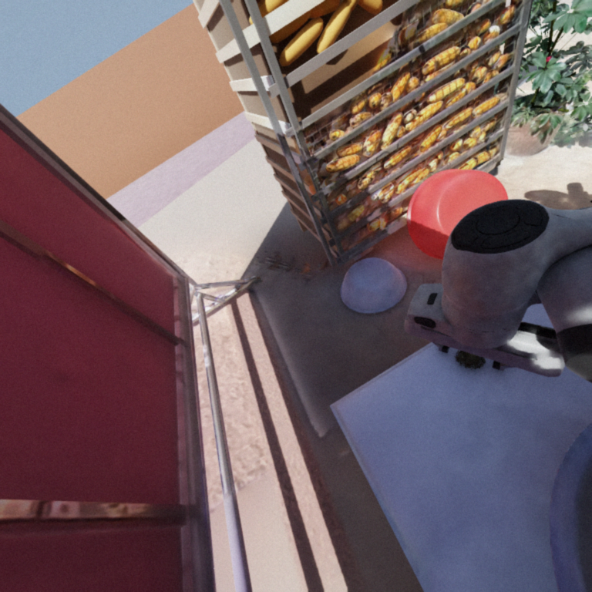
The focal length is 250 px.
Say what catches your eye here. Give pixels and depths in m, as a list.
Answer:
- small grey blue basin (367, 281): 1.248 m

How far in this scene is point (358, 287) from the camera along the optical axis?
1.245 m

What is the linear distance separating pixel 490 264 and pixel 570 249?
72 mm

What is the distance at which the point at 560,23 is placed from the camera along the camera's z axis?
1016mm

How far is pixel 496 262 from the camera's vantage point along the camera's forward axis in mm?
225

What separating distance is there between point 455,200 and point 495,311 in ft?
3.344

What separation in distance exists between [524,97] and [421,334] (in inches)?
77.01

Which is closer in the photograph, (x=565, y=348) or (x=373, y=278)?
(x=565, y=348)

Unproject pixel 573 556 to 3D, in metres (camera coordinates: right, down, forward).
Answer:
(0.246, 0.231, 0.222)

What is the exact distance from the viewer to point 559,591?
0.710 ft

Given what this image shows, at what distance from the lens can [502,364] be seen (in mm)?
394

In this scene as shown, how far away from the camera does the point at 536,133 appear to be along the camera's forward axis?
4.518ft

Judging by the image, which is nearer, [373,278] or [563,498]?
[563,498]

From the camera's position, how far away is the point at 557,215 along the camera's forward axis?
21.9 cm

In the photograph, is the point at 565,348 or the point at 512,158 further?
the point at 512,158

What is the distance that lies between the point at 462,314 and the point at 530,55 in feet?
5.672

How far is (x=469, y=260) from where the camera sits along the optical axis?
23.9 cm

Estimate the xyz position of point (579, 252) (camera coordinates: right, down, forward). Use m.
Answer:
(0.254, -0.039, 0.225)
